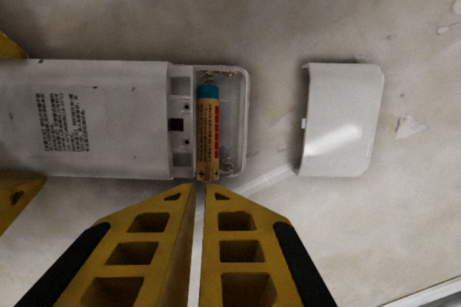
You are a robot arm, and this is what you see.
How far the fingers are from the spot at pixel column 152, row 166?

1 in.

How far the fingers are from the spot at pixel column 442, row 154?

5 in.

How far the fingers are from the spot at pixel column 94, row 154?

2 in.

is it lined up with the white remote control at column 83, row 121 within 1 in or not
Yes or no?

No.

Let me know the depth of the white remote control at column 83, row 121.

4 in.

